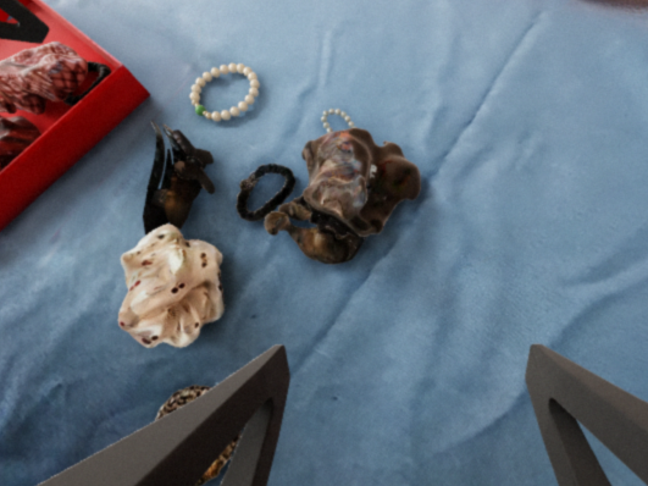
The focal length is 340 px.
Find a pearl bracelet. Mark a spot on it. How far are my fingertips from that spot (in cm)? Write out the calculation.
Where the fingertips would meet: at (405, 362), depth ~ 10.4 cm
Pearl bracelet: at (195, 92), depth ~ 34.7 cm
Ahead = object depth - fingertip depth = 34.7 - 10.4 = 24.3 cm
Right of the fingertips ~ -19.3 cm
Down from the fingertips ~ -19.0 cm
Straight-line distance = sqrt(ahead**2 + right**2 + down**2) = sqrt(24.3**2 + (-19.3)**2 + (-19.0)**2) = 36.4 cm
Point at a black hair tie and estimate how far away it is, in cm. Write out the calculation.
Location: (254, 178)
Opposite edges: (237, 212), (290, 168)
Apparent size = sqrt((290 - 237)**2 + (212 - 168)**2) = 69 px
Physical size ~ 6.1 cm
Distance from the camera = focal length * physical size / apparent size = 340 * 6.1 / 69 = 30.1 cm
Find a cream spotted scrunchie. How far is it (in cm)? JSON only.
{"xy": [162, 275], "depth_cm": 22.4}
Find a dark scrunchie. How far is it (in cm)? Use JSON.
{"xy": [354, 186], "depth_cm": 22.0}
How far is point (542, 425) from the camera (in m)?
0.09
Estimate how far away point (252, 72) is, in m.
0.34
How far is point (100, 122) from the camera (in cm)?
33.4
